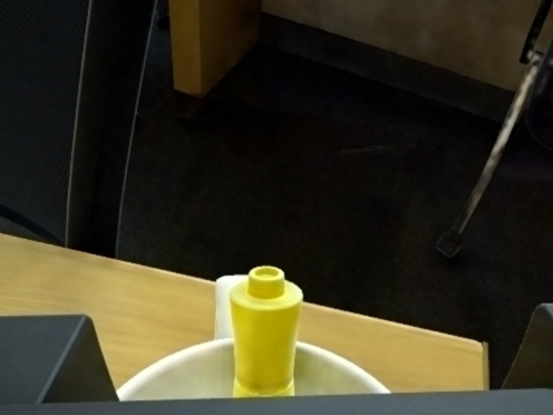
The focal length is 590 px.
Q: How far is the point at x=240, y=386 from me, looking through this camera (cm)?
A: Around 15.5 centimetres.
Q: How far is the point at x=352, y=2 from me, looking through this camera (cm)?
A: Around 161.0 centimetres.
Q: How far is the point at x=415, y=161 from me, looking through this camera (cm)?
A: Around 149.3 centimetres.
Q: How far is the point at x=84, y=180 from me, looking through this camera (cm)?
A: Around 28.5 centimetres.
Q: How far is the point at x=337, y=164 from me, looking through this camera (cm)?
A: Around 146.2 centimetres.
